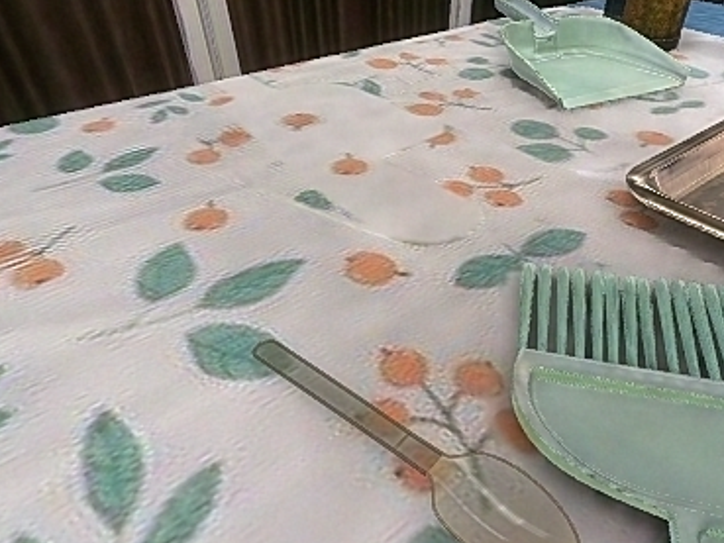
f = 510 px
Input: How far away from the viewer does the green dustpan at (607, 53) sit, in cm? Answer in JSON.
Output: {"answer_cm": 46.5}
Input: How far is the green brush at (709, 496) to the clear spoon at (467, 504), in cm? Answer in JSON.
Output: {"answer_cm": 7.0}
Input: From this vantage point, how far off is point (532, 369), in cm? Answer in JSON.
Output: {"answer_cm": 17.0}
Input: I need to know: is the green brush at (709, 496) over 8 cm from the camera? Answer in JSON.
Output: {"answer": true}
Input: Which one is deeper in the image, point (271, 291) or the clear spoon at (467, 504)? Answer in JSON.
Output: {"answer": "point (271, 291)"}
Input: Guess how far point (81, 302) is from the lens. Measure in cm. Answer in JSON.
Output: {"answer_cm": 23.3}
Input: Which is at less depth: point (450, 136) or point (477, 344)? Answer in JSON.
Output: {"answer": "point (477, 344)"}
